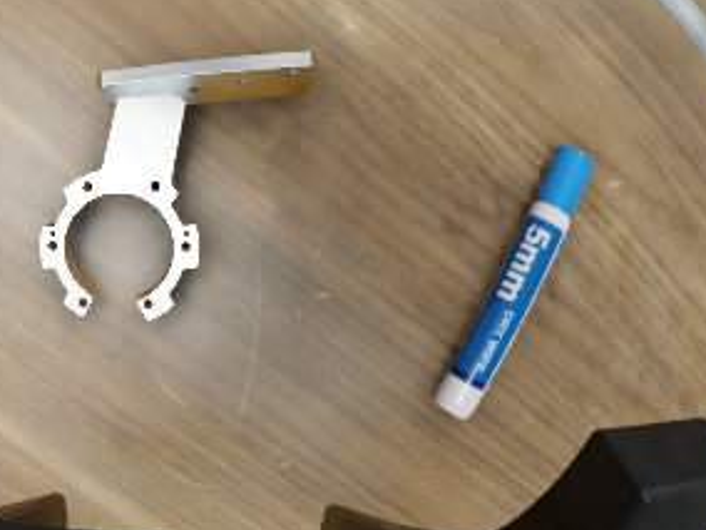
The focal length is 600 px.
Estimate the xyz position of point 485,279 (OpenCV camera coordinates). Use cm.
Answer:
(5.7, 0.6, 25.3)

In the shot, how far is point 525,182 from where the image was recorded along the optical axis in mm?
252

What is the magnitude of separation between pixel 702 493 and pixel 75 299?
20.3 cm

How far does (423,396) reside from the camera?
0.834ft

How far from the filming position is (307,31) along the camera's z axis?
224 millimetres

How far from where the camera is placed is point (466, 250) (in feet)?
0.82

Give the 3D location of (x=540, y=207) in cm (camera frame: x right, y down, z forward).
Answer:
(7.8, -2.3, 24.1)

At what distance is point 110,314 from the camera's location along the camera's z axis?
0.722 ft

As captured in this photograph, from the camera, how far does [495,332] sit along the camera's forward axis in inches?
9.39

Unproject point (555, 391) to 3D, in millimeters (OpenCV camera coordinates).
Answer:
(96, 57, 270)

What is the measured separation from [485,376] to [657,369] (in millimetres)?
113

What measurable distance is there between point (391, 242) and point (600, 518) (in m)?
0.19

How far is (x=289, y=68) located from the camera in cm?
19.2

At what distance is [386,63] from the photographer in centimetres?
23.2

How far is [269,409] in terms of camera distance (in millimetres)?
239
